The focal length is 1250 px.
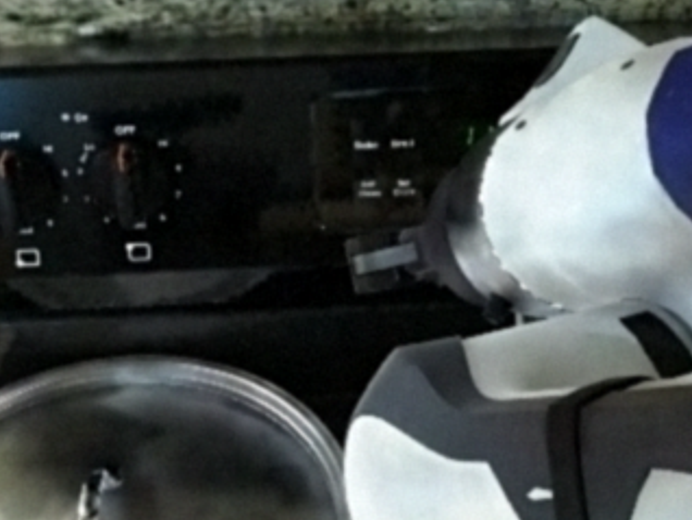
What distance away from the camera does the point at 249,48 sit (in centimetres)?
79.7

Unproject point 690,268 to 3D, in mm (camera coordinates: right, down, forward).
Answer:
(106, 3, 379)

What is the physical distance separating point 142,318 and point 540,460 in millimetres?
608

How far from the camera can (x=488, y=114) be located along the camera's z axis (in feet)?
2.579

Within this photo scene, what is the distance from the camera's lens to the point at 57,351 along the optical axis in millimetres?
906

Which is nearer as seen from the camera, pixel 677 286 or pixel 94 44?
pixel 677 286

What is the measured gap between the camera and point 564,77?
51.2cm

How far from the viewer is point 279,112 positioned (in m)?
0.785

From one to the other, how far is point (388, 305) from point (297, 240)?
0.334ft

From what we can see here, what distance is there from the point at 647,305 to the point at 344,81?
0.391 m

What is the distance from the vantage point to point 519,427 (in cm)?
32.4

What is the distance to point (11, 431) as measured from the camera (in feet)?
2.816

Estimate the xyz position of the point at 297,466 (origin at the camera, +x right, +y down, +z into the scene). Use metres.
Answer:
(-0.032, 0.135, 0.824)

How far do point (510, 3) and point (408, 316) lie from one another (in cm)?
23.2

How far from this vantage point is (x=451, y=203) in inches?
20.53

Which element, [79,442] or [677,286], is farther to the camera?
[79,442]
